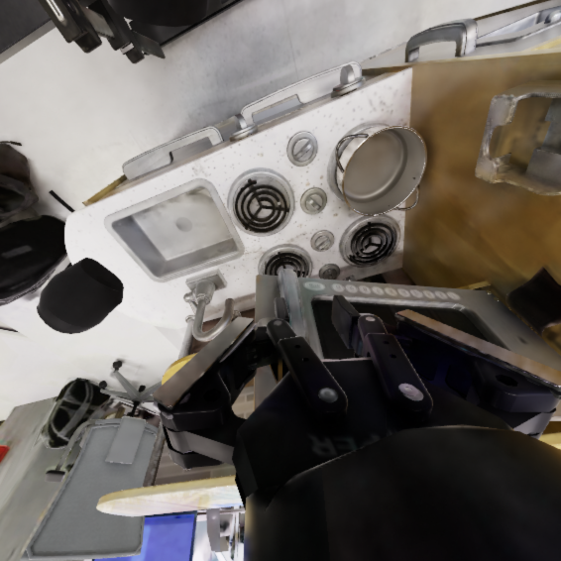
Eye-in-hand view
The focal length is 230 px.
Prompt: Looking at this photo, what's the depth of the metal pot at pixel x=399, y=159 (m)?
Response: Roughly 0.431m.

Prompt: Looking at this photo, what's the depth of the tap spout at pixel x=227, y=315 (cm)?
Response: Roughly 44.0cm.

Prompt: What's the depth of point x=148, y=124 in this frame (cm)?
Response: Roughly 84.6cm.

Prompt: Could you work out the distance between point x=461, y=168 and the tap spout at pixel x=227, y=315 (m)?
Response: Roughly 0.414m.

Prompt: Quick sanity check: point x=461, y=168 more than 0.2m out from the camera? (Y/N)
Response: Y.

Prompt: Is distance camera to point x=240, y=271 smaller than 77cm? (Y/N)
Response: Y.

